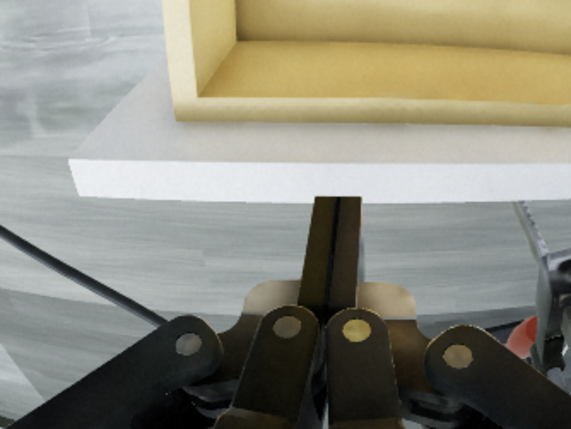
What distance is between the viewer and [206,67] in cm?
19.2

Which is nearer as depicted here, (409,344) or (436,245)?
(409,344)

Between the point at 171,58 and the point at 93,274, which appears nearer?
the point at 171,58

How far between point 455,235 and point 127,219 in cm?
93.5

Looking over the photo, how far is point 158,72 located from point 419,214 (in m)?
1.02

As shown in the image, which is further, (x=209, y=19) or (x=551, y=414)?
(x=209, y=19)

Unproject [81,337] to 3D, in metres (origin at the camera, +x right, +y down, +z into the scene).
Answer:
(-0.836, 0.508, 1.690)

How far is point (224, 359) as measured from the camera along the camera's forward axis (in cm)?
8.7

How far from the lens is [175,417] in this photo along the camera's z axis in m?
0.10

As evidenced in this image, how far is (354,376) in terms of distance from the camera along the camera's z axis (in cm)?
7.5

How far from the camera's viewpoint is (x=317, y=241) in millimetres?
105

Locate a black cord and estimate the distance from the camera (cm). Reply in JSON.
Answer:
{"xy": [2, 233], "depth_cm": 23.9}

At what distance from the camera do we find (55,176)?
3.978 feet

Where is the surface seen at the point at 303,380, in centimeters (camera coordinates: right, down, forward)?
(0.2, 2.9, 7.6)

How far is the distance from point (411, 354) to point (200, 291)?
54.85 inches

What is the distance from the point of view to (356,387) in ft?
0.24

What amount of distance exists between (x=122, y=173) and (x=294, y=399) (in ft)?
0.42

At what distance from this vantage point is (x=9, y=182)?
4.093 ft
